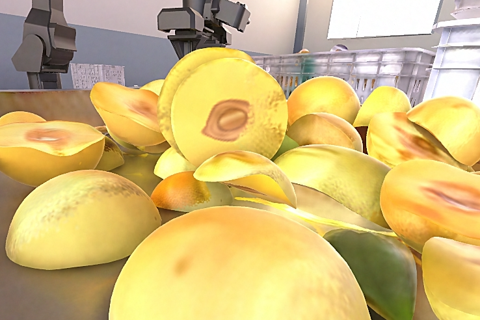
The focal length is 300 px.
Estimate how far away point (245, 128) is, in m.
0.172
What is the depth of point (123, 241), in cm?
12.3
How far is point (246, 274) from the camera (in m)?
0.065
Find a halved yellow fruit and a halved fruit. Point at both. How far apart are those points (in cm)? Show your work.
Halved yellow fruit: at (259, 115), depth ≈ 16.8 cm
Halved fruit: at (17, 151), depth ≈ 15.5 cm
Difference in the image plane ≈ 12.9 cm
Depth difference = 16.8 - 15.5 = 1.3 cm
Distance = √(difference in the image plane² + depth difference²) = √(12.9² + 1.3²) = 13.0 cm
